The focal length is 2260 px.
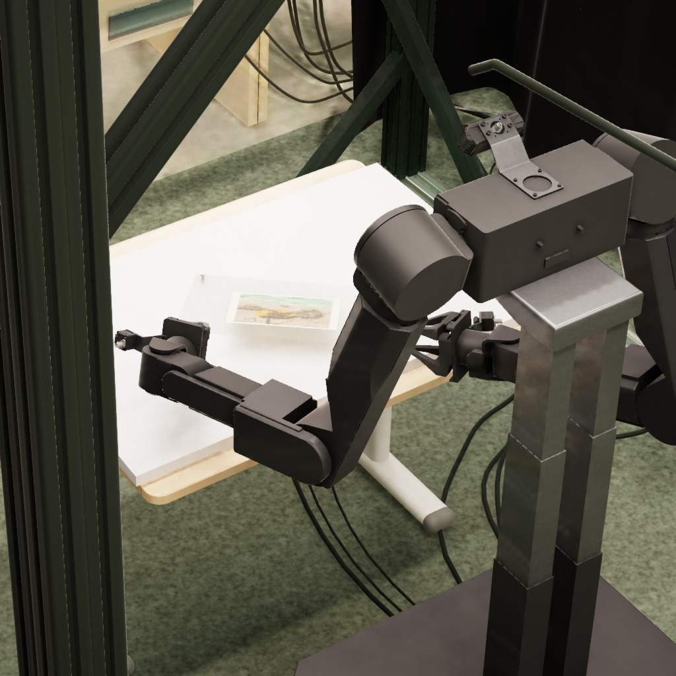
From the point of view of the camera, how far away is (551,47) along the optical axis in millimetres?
4969

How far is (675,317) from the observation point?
10.608 ft

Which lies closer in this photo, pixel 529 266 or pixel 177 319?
pixel 529 266

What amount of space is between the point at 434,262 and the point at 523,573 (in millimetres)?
594

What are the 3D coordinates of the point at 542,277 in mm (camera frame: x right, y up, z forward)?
(280, 83, 3089)

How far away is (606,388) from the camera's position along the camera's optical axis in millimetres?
3162

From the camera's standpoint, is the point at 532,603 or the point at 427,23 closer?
the point at 532,603

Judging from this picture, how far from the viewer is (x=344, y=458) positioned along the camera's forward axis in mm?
3194

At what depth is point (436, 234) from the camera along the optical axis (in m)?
2.976

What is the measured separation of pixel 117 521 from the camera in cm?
192.4

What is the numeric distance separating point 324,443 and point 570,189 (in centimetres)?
50.4

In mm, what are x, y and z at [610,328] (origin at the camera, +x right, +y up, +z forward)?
(373, 13, 3092)

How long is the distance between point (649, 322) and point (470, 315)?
0.406m

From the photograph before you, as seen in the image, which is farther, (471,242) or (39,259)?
(471,242)

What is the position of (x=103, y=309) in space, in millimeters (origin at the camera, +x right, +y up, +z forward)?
(-185, 22, 1781)

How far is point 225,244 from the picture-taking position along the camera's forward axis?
3907 mm

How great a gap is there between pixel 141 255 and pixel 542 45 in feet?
4.817

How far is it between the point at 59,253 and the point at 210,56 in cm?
19.8

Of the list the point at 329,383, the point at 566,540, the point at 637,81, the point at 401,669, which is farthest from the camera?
the point at 637,81

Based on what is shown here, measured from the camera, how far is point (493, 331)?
3.540 meters

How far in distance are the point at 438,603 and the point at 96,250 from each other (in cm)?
212.8

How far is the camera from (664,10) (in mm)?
4521

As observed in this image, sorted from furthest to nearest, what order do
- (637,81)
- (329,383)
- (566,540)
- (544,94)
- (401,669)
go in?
(637,81), (401,669), (566,540), (329,383), (544,94)
